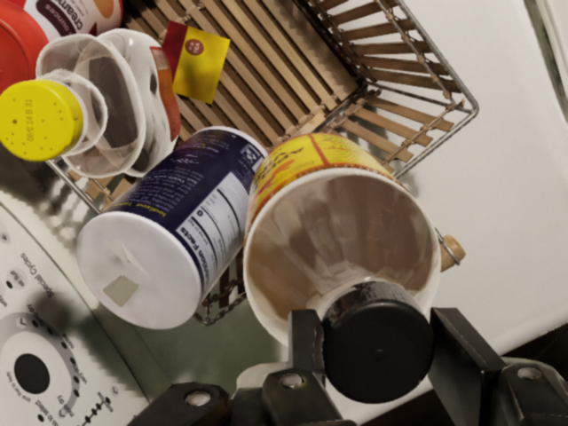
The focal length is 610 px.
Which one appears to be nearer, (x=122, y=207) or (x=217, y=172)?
(x=122, y=207)

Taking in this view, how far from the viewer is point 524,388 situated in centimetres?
11.5

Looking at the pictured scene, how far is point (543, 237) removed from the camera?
1.799ft

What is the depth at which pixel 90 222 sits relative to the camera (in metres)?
0.36

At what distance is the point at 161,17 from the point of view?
1.590 feet

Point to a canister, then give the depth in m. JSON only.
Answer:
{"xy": [161, 253], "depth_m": 0.349}

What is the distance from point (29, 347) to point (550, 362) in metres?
1.48

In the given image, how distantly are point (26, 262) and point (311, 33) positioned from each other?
29.5cm

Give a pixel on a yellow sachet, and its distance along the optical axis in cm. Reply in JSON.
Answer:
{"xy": [185, 45], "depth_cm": 48.7}

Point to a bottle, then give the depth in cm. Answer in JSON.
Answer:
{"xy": [306, 220], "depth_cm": 18.9}

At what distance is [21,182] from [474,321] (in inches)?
16.71

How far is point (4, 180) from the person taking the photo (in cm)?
50.0

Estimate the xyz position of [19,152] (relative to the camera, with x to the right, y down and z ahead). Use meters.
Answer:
(-0.114, -0.026, 0.261)

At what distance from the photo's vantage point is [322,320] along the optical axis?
160mm

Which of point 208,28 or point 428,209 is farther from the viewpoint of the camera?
point 428,209

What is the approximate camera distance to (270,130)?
0.51 m

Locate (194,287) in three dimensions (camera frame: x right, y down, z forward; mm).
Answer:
(-52, 43, 353)

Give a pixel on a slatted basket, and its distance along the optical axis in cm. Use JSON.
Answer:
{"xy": [309, 68], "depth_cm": 49.8}

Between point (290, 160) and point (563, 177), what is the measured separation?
0.38 m

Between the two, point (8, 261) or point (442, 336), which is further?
point (8, 261)

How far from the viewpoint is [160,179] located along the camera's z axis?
38.1 cm
